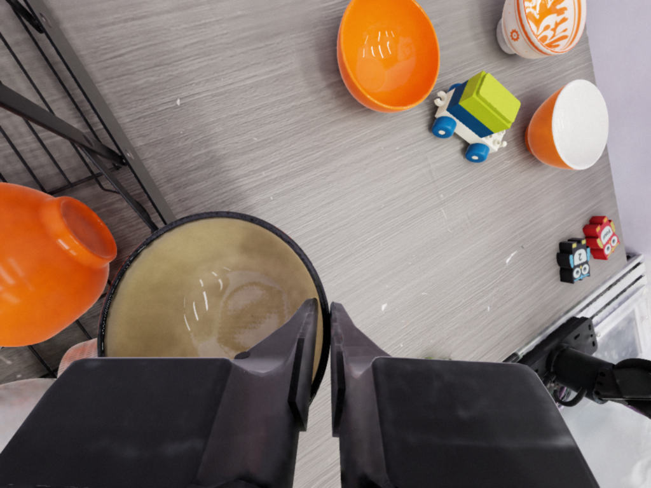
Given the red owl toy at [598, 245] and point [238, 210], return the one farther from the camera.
red owl toy at [598, 245]
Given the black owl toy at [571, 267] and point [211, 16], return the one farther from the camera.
black owl toy at [571, 267]
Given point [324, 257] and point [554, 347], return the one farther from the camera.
point [554, 347]
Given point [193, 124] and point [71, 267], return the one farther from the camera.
point [193, 124]
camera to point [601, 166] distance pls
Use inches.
18.2
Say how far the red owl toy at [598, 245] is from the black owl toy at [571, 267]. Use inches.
3.0
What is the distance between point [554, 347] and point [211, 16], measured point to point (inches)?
25.5
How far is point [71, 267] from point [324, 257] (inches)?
8.5
